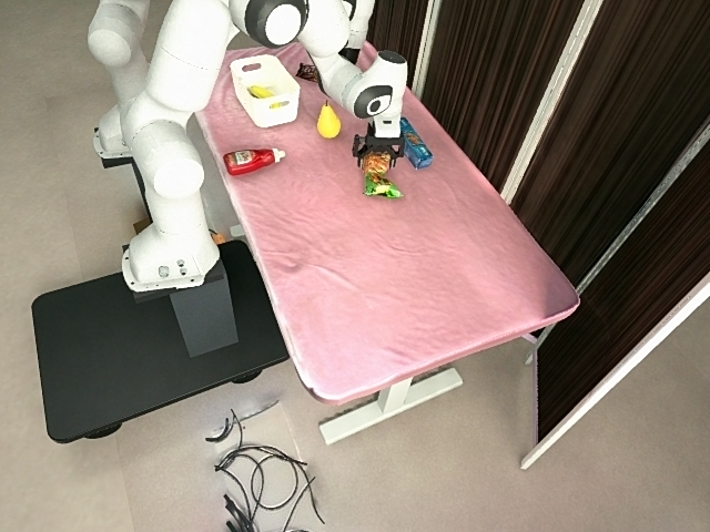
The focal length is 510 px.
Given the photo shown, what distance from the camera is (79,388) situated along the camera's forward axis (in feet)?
5.24

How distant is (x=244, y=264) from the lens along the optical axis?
1968mm

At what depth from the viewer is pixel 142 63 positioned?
129.3 cm

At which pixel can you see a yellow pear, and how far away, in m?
[325,122], 1.559 m

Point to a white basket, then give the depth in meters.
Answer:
(277, 82), 1.727 meters

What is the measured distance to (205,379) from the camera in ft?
5.42

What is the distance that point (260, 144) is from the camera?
156.4 cm

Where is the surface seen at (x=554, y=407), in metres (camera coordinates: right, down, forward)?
(0.620, 0.440, 1.585)

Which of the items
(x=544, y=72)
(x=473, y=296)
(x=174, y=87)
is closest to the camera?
(x=174, y=87)

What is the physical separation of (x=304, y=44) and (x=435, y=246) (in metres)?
0.61

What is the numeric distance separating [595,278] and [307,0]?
3.801 feet

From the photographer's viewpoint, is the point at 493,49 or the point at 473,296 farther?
the point at 493,49

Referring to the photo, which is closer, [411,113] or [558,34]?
[558,34]

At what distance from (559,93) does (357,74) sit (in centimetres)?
53.3

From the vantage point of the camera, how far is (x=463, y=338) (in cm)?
117.8

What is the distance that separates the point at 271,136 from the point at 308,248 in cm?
47.8

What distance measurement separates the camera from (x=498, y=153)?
1.63 m

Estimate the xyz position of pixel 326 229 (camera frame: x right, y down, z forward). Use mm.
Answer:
(-76, -96, 1360)

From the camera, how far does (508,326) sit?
1.21 metres

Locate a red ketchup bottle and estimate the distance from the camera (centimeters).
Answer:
(243, 164), 144.3 centimeters
